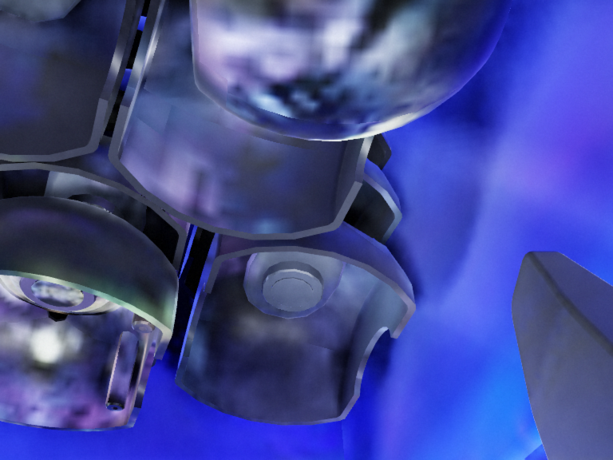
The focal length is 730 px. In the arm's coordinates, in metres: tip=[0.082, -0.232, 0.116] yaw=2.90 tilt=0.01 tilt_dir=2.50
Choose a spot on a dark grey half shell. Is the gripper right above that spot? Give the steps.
Dark grey half shell: pixel (294, 366)
Spot straight below the gripper: (253, 76)
Error right in the picture ~ 0.006 m
Error up in the picture ~ -0.142 m
Picture right, in the arm's axes = (cos(yaw), sin(yaw)) = (cos(2.90), sin(2.90)) = (-0.971, 0.239)
Picture up, in the arm's axes = (-sin(yaw), cos(yaw)) = (-0.239, -0.971)
Move = error right * picture right + error up * picture up = 0.006 * (-0.971, 0.239) + (-0.142) * (-0.239, -0.971) = (0.028, 0.139) m
New position = tip + move = (0.082, -0.232) + (0.028, 0.139) = (0.110, -0.093) m
Distance to move = sqrt(0.028**2 + 0.139**2) = 0.142 m
Lined up (within 0.02 m)? 0.142 >= 0.02, so no
